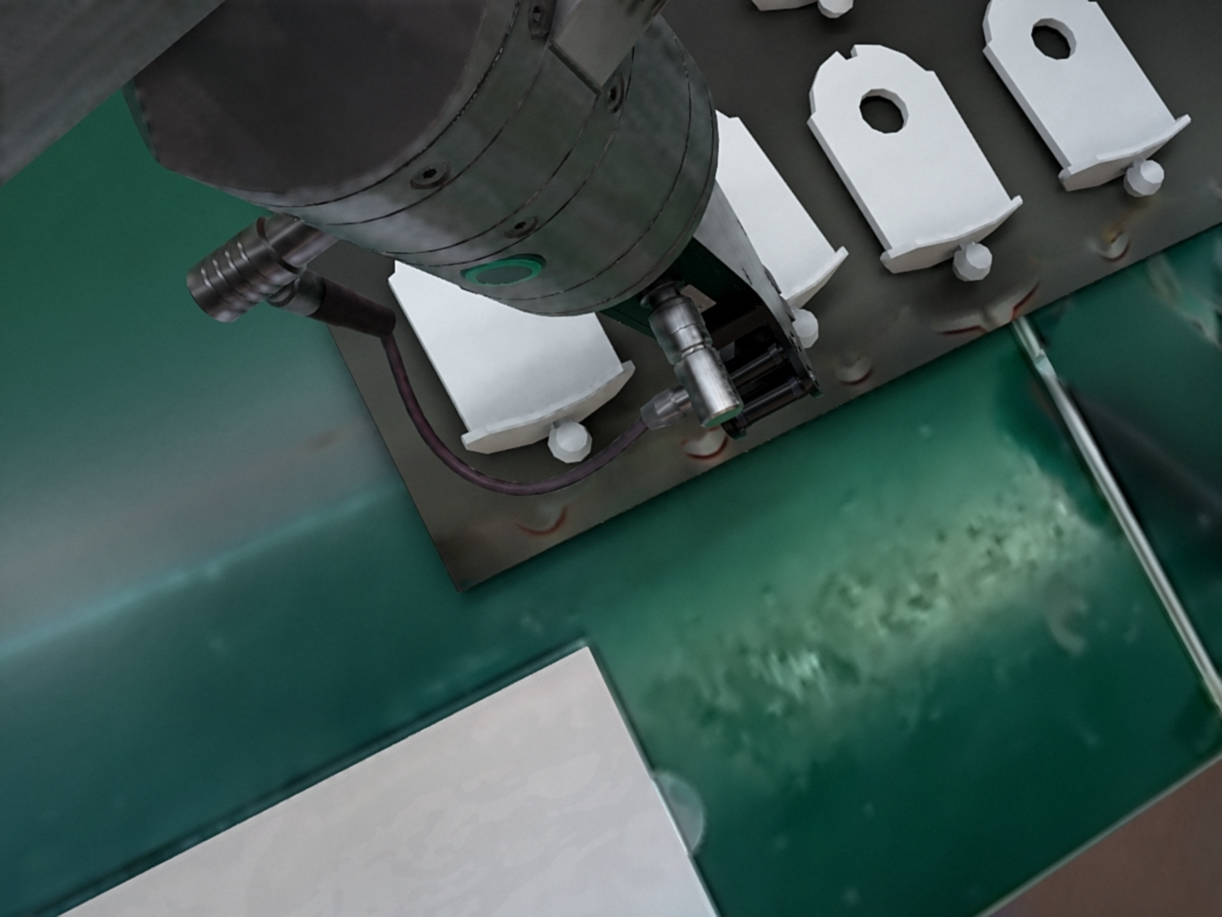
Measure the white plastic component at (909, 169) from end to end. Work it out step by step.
Actual size: about 9.9 cm
Edge pixels: (831, 56), (984, 277)
Apparent size = sqrt((984 - 831)^2 + (277 - 56)^2) = 269 px
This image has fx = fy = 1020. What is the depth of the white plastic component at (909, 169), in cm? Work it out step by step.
Distance = focal length * actual size / apparent size = 1020 * 9.9 / 269 = 37.5 cm
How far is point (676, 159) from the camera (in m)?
0.160
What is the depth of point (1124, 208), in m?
0.397
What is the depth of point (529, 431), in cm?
31.5
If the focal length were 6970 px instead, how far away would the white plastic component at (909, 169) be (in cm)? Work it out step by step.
Distance = focal length * actual size / apparent size = 6970 * 9.9 / 269 = 256.5 cm
